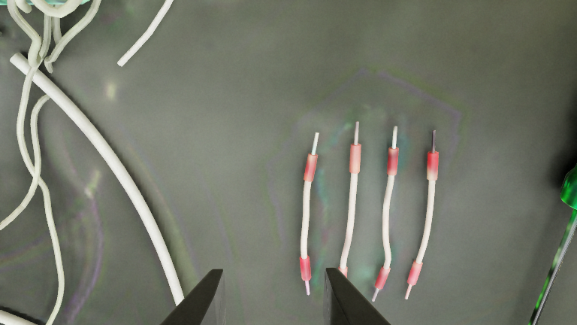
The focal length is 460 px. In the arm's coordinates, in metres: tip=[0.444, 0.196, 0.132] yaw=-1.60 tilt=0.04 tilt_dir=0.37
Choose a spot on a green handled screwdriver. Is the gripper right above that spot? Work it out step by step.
Green handled screwdriver: pixel (571, 198)
Where the gripper would land: (277, 175)
Error right in the image ≈ 0.107 m
Error up in the image ≈ -0.004 m
Image right, in the arm's axes = (cos(yaw), sin(yaw)) = (cos(-1.60), sin(-1.60)) = (-0.029, -1.000)
Image up, in the arm's axes = (-sin(yaw), cos(yaw)) = (1.000, -0.029)
Move = error right × image right + error up × image up = 0.107 × (-0.029, -1.000) + (-0.004) × (1.000, -0.029) = (-0.007, -0.107) m
Goal = tip + move = (0.444, 0.196) + (-0.007, -0.107) = (0.437, 0.089) m
Distance to move = √((-0.007)² + (-0.107)²) = 0.107 m
Lined up (within 0.02 m)? 0.107 ≥ 0.02, so no
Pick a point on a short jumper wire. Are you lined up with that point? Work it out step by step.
Short jumper wire: pixel (312, 158)
Where the gripper would land: (277, 175)
Error right in the image ≈ 0.013 m
Error up in the image ≈ 0.008 m
Image right, in the arm's axes = (cos(yaw), sin(yaw)) = (cos(-1.60), sin(-1.60)) = (-0.029, -1.000)
Image up, in the arm's axes = (-sin(yaw), cos(yaw)) = (1.000, -0.029)
Move = error right × image right + error up × image up = 0.013 × (-0.029, -1.000) + 0.008 × (1.000, -0.029) = (0.008, -0.013) m
Goal = tip + move = (0.444, 0.196) + (0.008, -0.013) = (0.452, 0.183) m
Distance to move = √(0.008² + (-0.013)²) = 0.015 m
Lined up (within 0.02 m)? 0.015 < 0.02, so yes
